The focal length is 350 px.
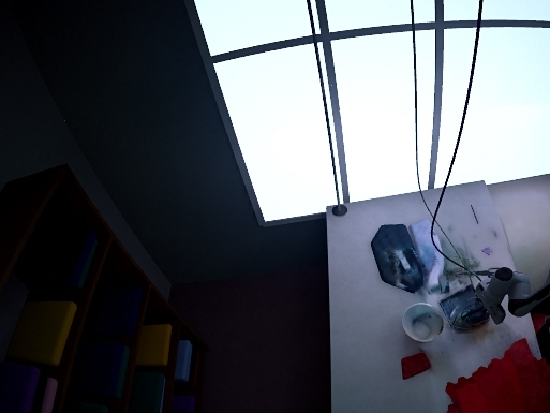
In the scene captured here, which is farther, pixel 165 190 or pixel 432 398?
pixel 165 190

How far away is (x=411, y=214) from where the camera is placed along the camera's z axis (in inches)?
81.51

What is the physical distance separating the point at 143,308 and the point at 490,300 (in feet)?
5.477

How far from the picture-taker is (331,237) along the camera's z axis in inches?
82.05

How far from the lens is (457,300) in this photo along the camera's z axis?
1578 mm

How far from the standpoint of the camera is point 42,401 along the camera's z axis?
92.8 centimetres

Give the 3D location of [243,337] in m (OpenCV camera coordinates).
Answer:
(-0.240, 0.983, 2.529)

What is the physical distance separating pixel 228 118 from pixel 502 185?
6.405 feet

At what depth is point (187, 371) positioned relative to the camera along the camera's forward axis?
6.885 feet

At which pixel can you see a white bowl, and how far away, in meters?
(417,320), 1.557 meters

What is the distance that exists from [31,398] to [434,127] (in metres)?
2.349

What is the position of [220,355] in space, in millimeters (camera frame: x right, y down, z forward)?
(-415, 1108, 2454)

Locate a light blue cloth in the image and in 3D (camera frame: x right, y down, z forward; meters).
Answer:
(428,256), at (0.835, 0.279, 1.791)

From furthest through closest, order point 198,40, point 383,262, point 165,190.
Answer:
point 165,190 → point 383,262 → point 198,40

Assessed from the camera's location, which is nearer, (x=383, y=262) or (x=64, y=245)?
(x=64, y=245)

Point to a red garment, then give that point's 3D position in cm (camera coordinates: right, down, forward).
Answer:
(516, 406), at (104.4, 88.9, 111.9)

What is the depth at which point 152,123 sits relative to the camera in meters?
1.921

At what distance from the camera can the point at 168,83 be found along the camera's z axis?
175.0 cm

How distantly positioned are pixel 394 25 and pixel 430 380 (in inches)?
66.59

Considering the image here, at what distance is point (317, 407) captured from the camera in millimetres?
2033
